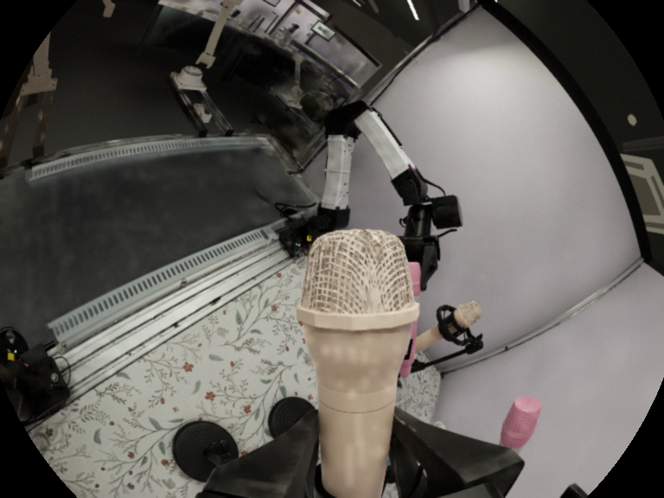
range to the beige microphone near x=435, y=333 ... 45.6 centimetres.
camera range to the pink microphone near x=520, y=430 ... 16.0 centimetres.
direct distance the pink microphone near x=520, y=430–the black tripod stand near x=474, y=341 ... 27.7 centimetres.
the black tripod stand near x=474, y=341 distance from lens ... 42.4 centimetres.
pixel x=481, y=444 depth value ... 4.6 centimetres.
